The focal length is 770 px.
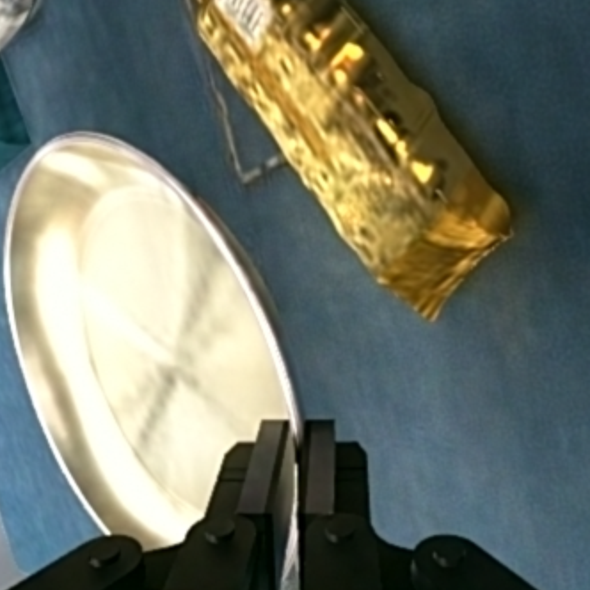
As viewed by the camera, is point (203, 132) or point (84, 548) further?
point (203, 132)

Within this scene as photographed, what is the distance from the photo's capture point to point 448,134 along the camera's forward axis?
1.014 ft

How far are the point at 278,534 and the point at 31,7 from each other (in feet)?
1.589

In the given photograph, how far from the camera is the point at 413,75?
32.1 centimetres

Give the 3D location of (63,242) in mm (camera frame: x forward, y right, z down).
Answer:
(245, -70, -16)

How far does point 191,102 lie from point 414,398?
0.673ft

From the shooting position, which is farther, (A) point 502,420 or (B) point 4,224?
(B) point 4,224

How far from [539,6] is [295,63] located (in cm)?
9.4

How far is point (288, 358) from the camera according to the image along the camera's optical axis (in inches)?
6.65

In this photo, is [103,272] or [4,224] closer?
[103,272]

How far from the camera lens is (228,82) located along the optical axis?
0.409 meters

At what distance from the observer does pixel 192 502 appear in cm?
23.7

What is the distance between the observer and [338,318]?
39.5 cm

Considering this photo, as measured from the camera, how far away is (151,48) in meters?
0.449

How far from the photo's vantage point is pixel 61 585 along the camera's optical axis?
12.3cm

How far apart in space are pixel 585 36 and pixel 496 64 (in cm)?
3.7

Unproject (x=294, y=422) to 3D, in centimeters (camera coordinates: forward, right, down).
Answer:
(16.3, 0.0, 2.7)

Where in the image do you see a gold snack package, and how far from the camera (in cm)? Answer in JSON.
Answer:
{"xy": [352, 80], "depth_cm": 30.0}
